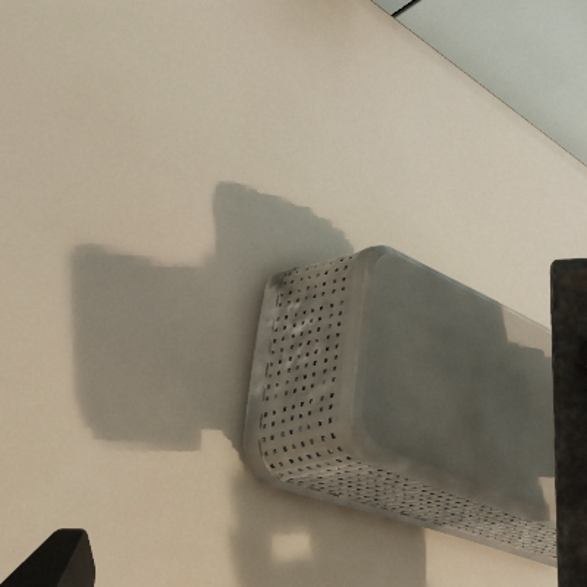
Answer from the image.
- Gripper needs to go left or right to reach pixel 222,326?
A. right
B. left
- B.
- Is pixel 209,147 within 3.7cm of the gripper's line of approach?
A. No
B. Yes
- A.
- Estimate the distance from the camera to the grey basket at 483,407.
A. 38cm
B. 64cm
C. 108cm
D. 22cm
- A.
- How far past the fingertips, in the pointing direction, is pixel 209,147?
A. 28cm
B. 18cm
- A.
